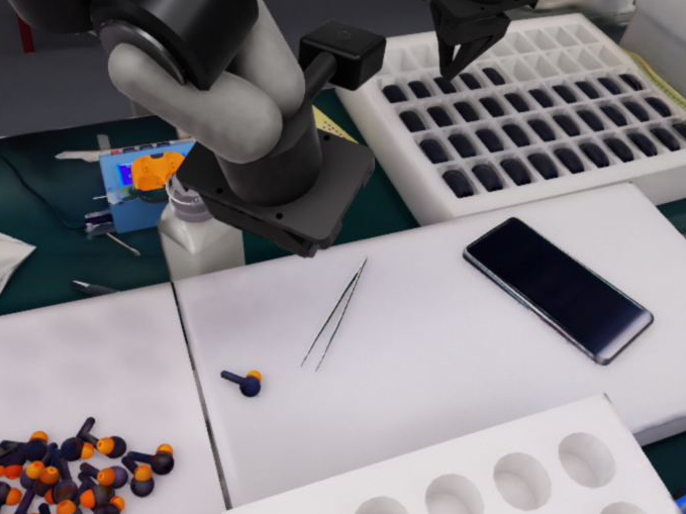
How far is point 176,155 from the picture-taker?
0.620 m

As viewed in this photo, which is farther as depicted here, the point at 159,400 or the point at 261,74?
the point at 159,400

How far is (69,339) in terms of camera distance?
49.0cm

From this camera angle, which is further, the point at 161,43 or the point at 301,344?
the point at 301,344

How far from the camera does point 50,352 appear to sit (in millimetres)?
480

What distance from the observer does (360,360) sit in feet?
1.628

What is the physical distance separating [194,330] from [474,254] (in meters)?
0.261

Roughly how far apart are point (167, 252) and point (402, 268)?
216 mm

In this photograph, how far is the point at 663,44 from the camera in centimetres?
93.4

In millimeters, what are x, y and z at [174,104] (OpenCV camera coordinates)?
(-74, -66, 275)

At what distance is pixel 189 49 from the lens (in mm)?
258

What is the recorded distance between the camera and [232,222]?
380 millimetres

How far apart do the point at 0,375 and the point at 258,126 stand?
0.315 meters

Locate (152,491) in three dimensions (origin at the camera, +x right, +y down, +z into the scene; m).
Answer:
(-0.129, 0.159, 0.406)

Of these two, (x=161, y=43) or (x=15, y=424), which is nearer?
(x=161, y=43)

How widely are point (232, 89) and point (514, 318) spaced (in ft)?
1.132

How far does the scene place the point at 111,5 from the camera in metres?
0.254

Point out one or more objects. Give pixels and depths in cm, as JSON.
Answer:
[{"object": "small orange-tipped plug", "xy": [13, 471], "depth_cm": 40.2}, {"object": "black phone", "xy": [506, 244], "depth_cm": 58.8}]
